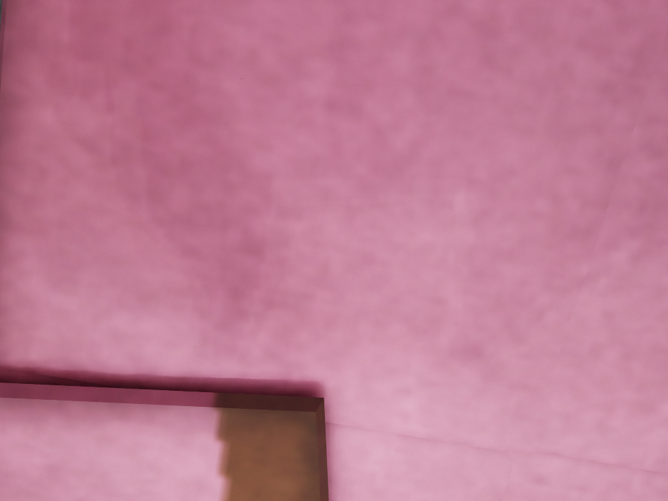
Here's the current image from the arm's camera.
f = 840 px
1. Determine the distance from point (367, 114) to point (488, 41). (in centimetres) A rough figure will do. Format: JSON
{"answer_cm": 2}
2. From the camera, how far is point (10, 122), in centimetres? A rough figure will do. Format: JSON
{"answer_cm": 11}
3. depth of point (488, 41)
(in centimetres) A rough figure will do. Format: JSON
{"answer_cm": 11}
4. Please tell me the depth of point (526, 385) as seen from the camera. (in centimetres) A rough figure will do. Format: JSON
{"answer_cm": 12}
